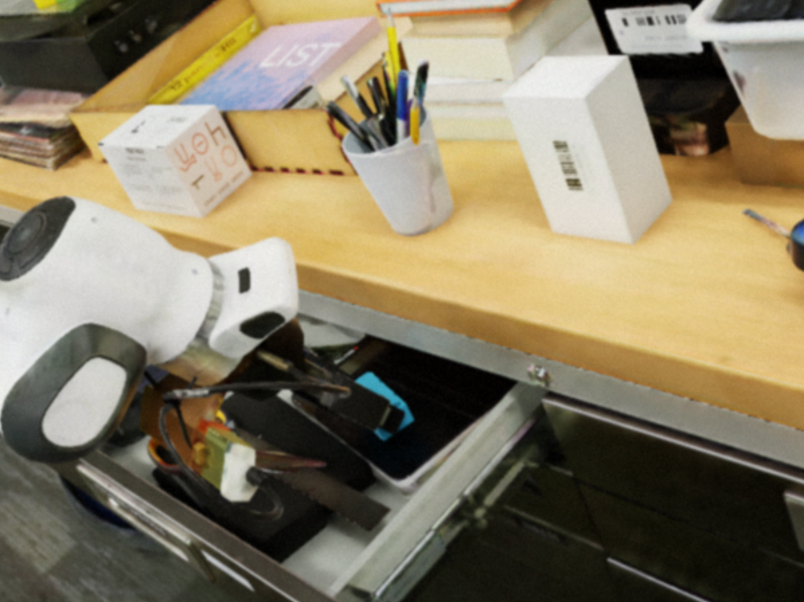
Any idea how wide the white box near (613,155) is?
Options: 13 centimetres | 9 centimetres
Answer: 9 centimetres
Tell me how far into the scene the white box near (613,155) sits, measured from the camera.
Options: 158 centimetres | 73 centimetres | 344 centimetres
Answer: 73 centimetres
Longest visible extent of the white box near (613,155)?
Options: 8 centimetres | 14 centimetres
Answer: 14 centimetres
